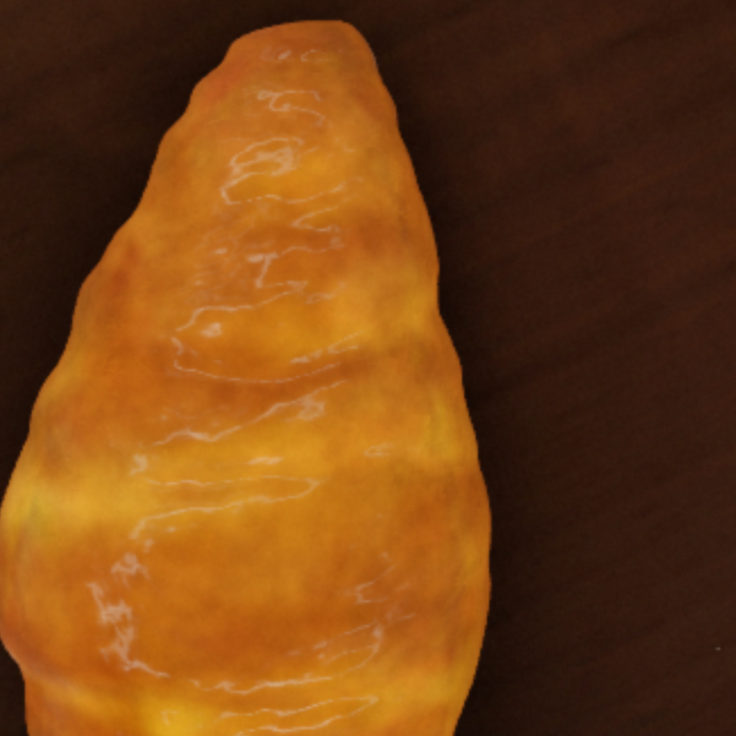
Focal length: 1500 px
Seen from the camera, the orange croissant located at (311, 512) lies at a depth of 0.192 m.
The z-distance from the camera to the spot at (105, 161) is 0.230 m.
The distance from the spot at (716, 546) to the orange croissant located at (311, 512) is 0.083 m.
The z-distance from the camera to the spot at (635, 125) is 0.235 m.
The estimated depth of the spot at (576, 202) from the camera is 0.236 m.
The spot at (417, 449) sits 0.201 m from the camera.
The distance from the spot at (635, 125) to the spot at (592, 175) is 0.010 m.
